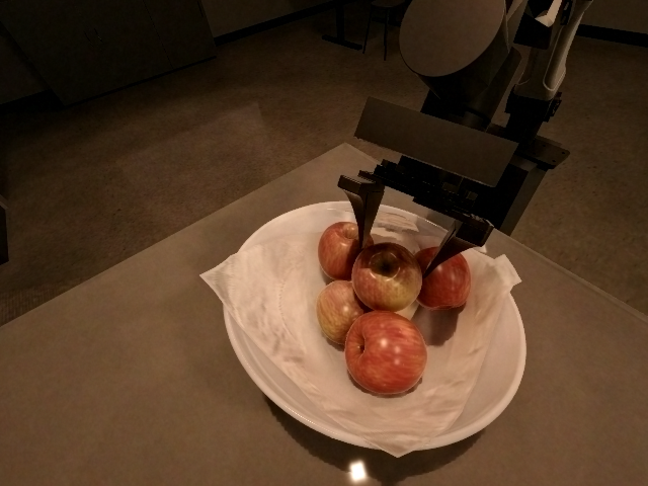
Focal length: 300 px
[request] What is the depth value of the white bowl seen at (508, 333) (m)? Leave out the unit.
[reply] 0.317
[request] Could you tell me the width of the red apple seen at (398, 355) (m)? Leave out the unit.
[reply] 0.084
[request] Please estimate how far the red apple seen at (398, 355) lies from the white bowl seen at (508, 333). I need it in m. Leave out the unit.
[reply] 0.128
